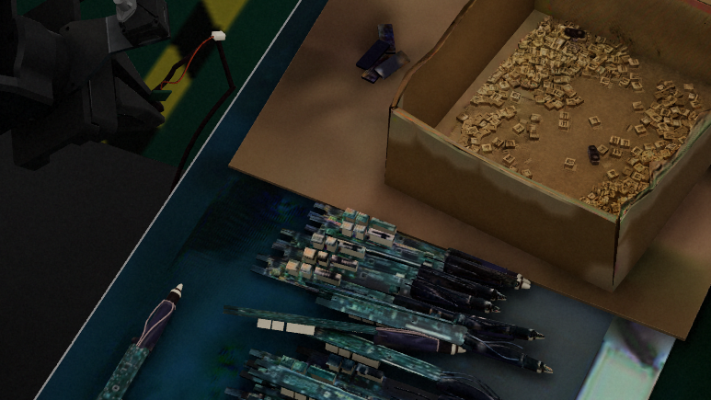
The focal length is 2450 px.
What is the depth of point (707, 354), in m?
1.520
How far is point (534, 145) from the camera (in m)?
1.631
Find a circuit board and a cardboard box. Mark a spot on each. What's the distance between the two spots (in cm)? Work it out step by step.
Circuit board: pixel (422, 345), depth ≈ 150.8 cm
Cardboard box: pixel (510, 134), depth ≈ 163.8 cm
Offset across the image ≈ 14.3 cm
Depth offset = 163.8 − 150.8 = 13.0 cm
Straight-line distance = √(offset across the image² + depth offset²) = √(14.3² + 13.0²) = 19.3 cm
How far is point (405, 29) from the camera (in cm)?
171.0
